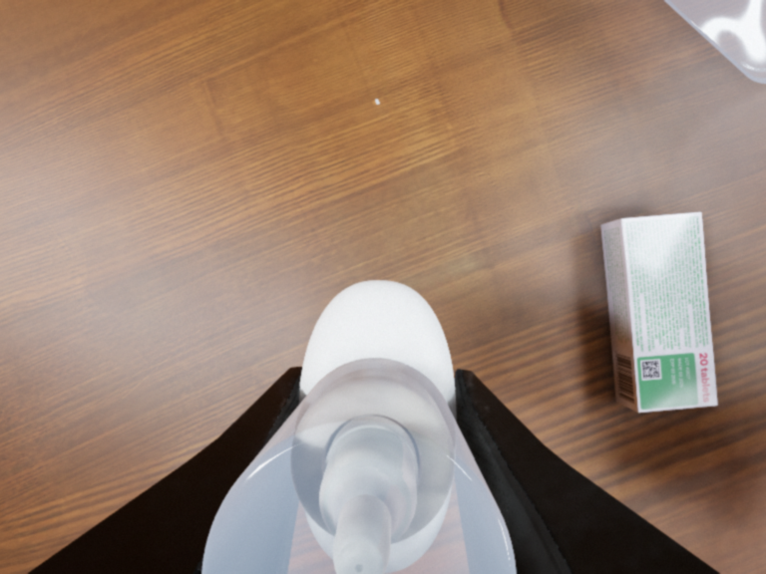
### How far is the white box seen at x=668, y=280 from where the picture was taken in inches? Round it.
10 inches

